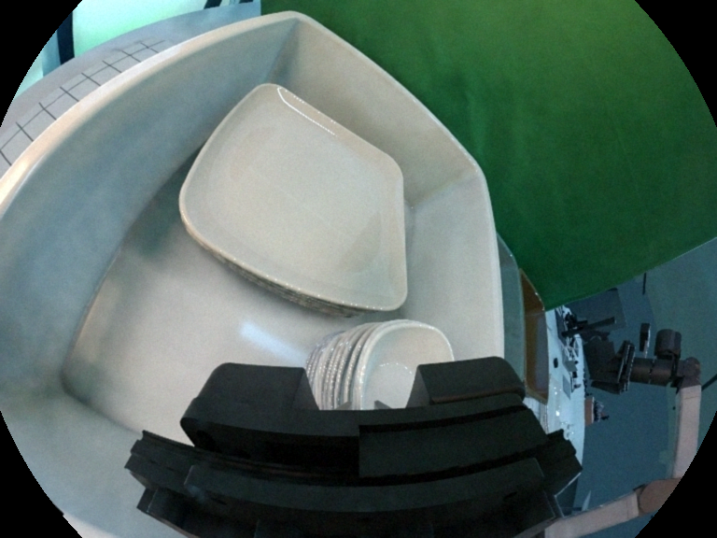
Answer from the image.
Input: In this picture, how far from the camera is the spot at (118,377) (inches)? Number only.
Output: 5.5
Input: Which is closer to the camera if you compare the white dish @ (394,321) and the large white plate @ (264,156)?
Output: white dish
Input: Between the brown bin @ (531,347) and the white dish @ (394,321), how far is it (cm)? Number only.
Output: 62.4
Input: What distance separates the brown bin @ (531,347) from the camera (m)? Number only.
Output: 0.600
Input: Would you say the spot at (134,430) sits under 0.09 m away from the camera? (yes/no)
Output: no
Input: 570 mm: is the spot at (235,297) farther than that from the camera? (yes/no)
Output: no
